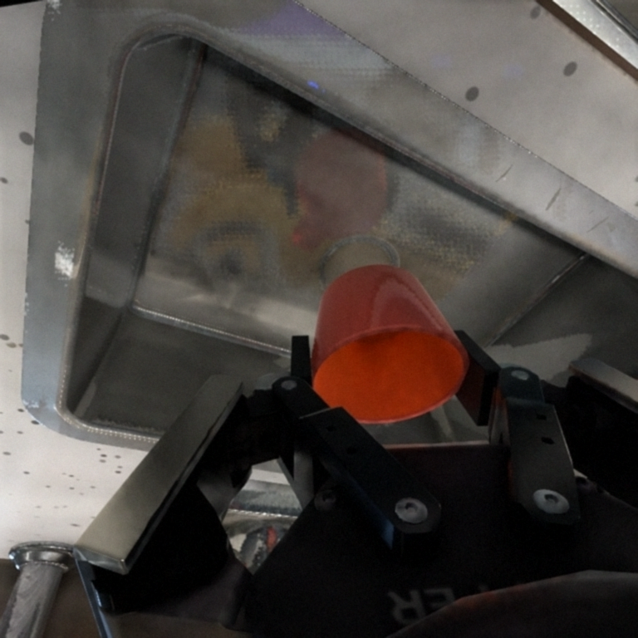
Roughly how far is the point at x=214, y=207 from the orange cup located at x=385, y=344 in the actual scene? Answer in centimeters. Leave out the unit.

9.9

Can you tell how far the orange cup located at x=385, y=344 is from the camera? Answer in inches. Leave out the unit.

7.3

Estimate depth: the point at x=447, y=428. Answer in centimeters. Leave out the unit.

27.4

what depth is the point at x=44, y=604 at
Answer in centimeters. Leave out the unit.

25.0

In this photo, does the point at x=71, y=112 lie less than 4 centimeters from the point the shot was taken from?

no

